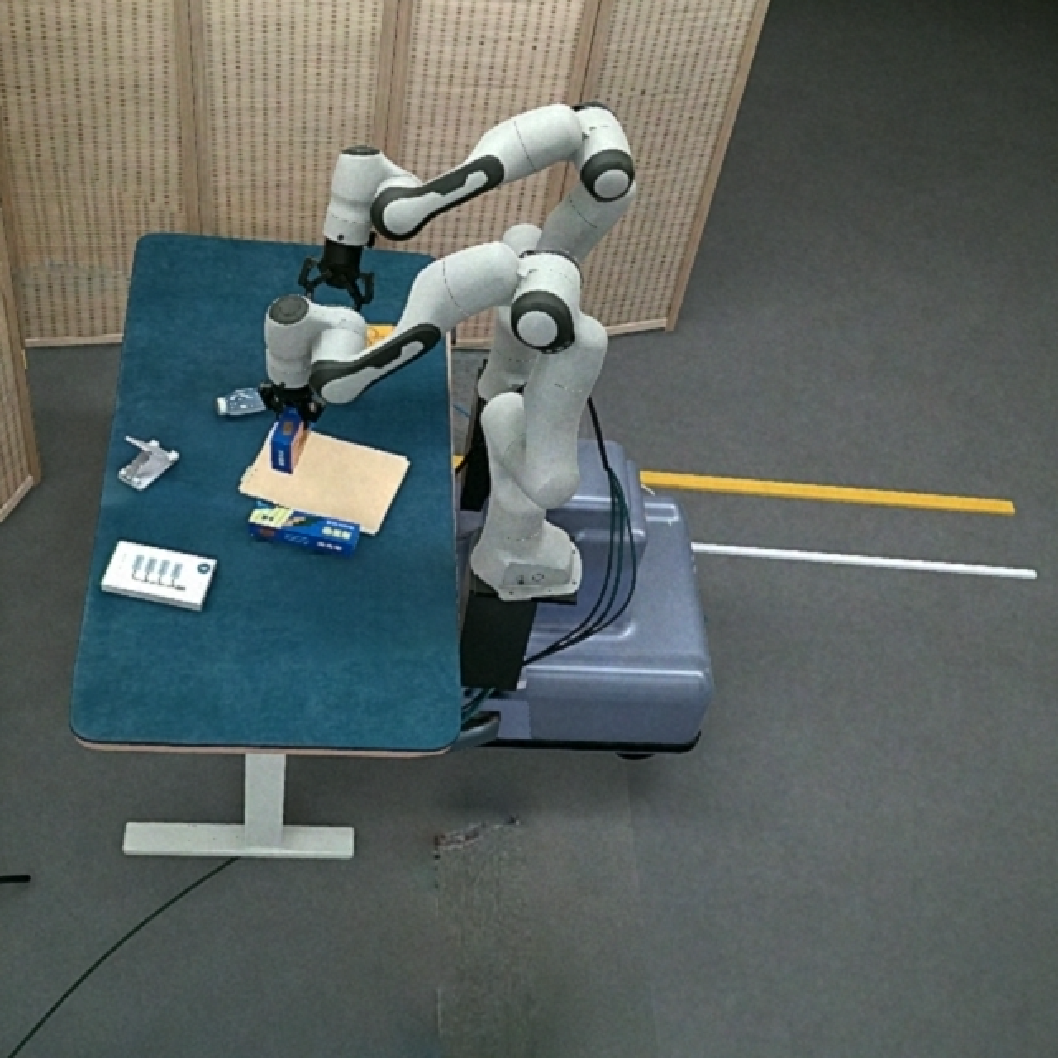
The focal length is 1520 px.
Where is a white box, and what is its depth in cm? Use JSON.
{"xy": [176, 581], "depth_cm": 289.9}
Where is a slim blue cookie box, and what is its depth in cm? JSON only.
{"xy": [271, 523], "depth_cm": 300.0}
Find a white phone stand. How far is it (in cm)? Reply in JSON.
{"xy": [142, 468], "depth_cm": 308.6}
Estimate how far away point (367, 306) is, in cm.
351.2
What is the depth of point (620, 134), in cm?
288.6
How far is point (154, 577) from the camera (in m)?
2.897
